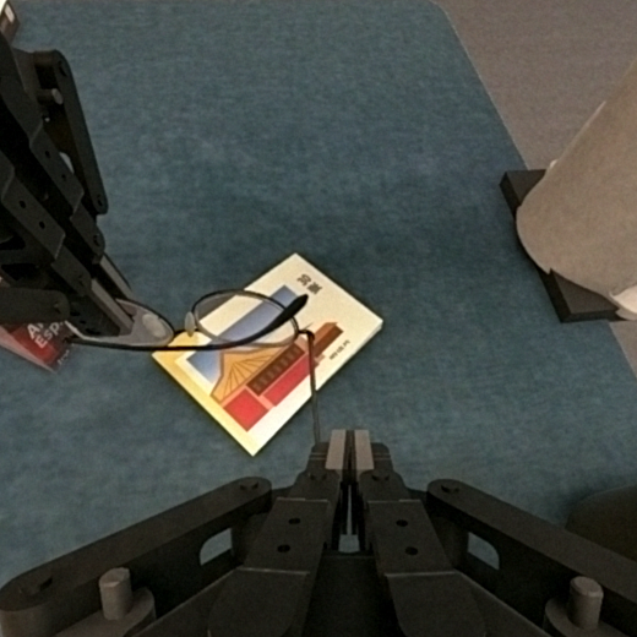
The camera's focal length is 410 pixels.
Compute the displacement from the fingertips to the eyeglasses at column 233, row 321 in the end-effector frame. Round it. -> Left by 2 in, up by 2 in and forward by 3 in.
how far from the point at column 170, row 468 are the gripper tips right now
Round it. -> 7 in.
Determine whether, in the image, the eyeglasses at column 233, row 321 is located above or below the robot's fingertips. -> Above.
